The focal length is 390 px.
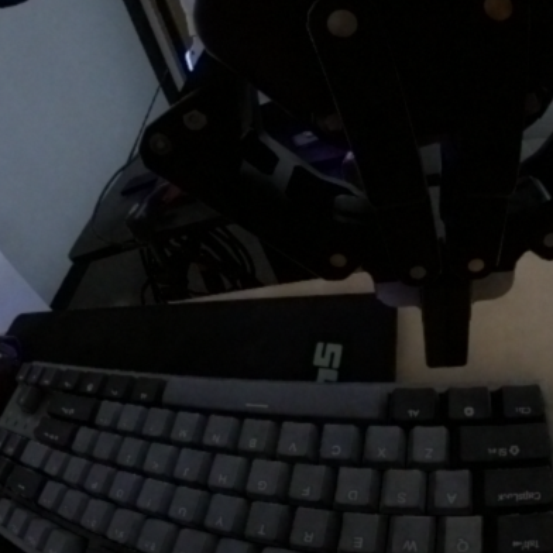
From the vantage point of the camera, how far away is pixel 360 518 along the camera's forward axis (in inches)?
4.83

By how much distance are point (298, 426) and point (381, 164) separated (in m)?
0.127

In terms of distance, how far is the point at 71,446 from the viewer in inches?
7.62

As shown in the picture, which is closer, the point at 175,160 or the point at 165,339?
the point at 175,160

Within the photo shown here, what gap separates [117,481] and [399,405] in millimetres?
140

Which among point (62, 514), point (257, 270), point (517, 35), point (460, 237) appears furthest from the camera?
point (257, 270)

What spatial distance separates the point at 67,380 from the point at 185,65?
0.890 m

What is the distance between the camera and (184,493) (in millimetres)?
151

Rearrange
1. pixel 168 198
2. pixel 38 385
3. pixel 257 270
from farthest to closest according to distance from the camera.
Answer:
1. pixel 257 270
2. pixel 168 198
3. pixel 38 385

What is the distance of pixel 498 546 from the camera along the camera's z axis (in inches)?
3.75

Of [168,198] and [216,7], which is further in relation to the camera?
[168,198]

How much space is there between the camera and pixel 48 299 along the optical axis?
1694mm

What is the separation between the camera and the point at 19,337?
13.62 inches

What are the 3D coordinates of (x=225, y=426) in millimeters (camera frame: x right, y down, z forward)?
(-25, 69, 172)

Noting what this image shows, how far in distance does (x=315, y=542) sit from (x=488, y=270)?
11.3 cm

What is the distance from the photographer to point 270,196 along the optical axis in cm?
8.4

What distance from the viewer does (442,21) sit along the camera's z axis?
5.3 centimetres

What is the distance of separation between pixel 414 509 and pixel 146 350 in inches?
8.24

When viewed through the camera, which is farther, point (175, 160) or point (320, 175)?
point (320, 175)

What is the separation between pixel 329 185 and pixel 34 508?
235mm

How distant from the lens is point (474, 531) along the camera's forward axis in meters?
0.103

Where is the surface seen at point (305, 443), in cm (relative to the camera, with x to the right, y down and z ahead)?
(1.1, 7.0, 15.4)

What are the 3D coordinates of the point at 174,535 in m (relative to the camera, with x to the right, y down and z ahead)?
(-0.047, 0.109, 0.138)
